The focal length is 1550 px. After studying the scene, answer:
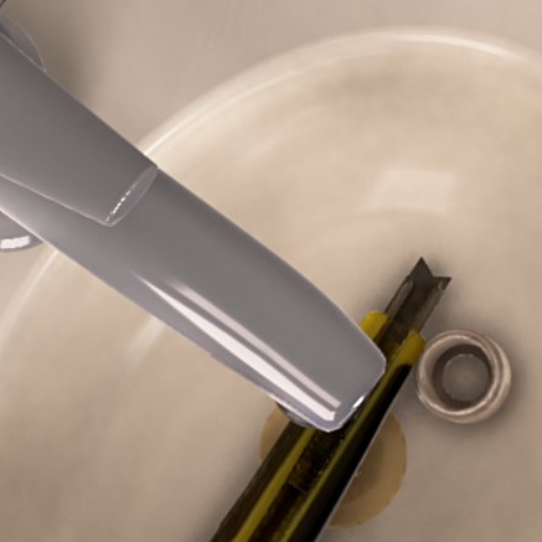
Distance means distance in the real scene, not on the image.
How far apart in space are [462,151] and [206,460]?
0.507 feet

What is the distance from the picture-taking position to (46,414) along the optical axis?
0.568 m

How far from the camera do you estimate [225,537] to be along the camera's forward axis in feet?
1.859

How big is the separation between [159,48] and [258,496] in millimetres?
167

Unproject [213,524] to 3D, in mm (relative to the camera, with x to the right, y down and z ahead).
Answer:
(-22, 98, 596)

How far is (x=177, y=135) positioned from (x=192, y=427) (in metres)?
0.127

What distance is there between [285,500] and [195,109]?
149mm

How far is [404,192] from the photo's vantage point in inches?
23.96

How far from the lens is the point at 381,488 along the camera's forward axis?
597 millimetres

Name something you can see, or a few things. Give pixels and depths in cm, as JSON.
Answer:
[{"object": "small white ring nut", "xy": [428, 365], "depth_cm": 59.5}]

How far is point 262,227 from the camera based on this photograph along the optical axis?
1.989 ft

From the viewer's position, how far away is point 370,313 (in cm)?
59.4

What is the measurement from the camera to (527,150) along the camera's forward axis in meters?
0.579

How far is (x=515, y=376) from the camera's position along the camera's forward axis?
599mm

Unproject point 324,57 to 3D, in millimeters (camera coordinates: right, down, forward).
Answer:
(18, -74, 540)
